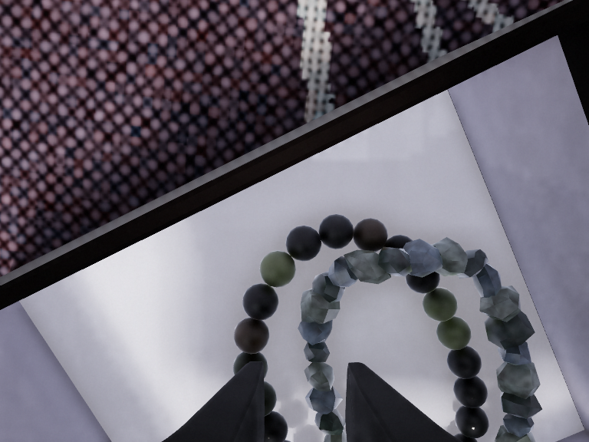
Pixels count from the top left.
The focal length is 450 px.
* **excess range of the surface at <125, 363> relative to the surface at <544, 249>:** 2.2 cm
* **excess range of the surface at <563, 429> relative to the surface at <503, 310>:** 2.3 cm
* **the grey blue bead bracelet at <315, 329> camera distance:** 10.2 cm
